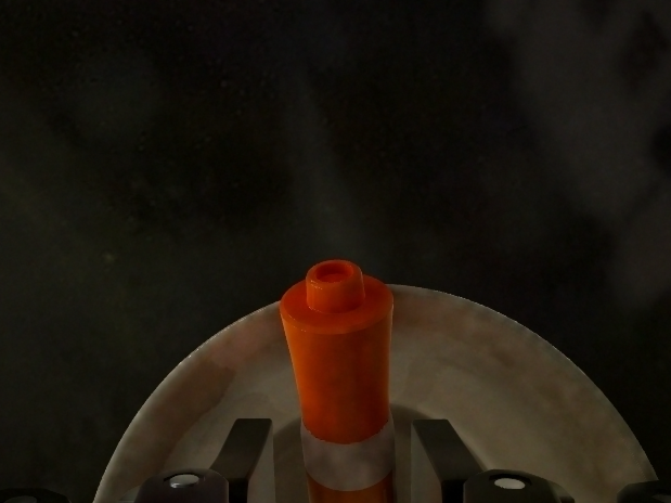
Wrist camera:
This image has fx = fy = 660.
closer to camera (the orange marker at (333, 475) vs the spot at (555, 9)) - the orange marker at (333, 475)
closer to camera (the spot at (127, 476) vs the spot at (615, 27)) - the spot at (127, 476)
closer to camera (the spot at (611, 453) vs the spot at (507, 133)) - the spot at (611, 453)
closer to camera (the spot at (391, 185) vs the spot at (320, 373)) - the spot at (320, 373)
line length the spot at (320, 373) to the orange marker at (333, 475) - 2.2 cm
